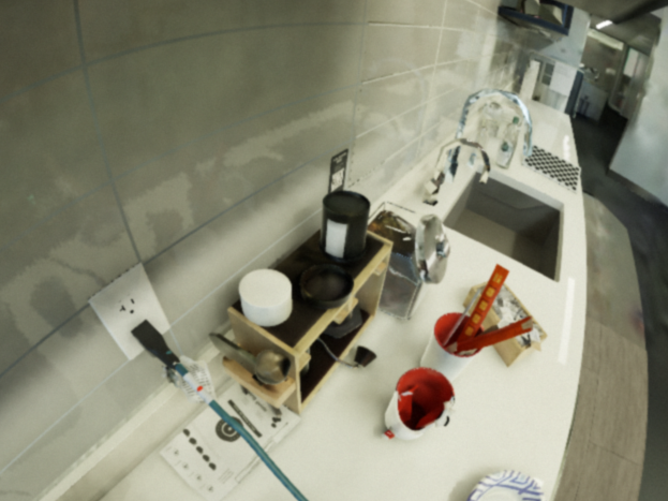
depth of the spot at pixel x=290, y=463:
44.1 centimeters.
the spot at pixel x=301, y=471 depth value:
43.4 centimeters.
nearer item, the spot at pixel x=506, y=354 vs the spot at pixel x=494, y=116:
The spot at pixel x=506, y=354.
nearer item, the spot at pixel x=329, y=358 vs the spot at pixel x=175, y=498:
The spot at pixel x=175, y=498.
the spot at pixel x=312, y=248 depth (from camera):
51.6 centimeters.
